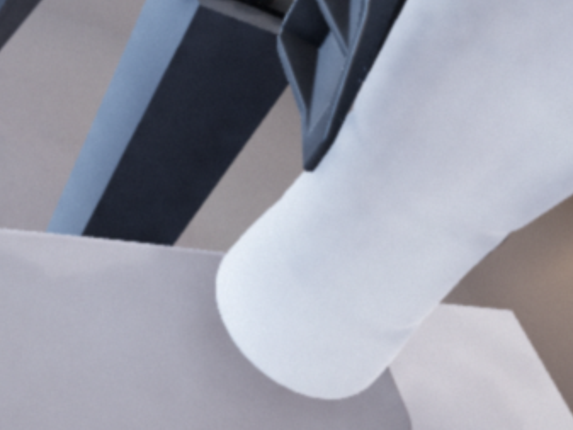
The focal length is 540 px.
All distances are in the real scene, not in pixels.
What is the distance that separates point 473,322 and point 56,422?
343 millimetres

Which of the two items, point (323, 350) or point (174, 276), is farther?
point (174, 276)

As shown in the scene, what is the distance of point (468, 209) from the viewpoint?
0.128 m

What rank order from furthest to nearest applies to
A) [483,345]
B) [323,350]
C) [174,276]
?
[483,345], [174,276], [323,350]

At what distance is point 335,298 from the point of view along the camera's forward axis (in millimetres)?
149

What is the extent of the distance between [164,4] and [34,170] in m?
0.810

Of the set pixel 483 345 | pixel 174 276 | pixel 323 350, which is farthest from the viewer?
pixel 483 345

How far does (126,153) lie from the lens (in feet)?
2.071

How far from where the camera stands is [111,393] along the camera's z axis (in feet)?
0.529

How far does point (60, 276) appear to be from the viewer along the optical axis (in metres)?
0.176

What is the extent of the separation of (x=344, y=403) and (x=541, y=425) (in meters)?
0.239

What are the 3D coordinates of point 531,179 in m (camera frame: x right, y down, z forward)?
(0.050, -0.007, 0.120)

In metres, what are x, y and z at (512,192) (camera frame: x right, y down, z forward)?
(0.047, -0.004, 0.123)

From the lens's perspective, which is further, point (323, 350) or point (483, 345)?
point (483, 345)

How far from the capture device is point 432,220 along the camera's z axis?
132 mm

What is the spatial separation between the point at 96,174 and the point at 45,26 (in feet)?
3.757

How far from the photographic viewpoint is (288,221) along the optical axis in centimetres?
15.7

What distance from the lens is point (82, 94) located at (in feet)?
4.937

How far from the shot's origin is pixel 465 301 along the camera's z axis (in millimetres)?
1945

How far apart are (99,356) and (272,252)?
0.065 m

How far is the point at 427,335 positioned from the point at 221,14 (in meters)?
0.350

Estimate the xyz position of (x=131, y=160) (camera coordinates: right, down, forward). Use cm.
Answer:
(-19.0, -6.5, 64.2)
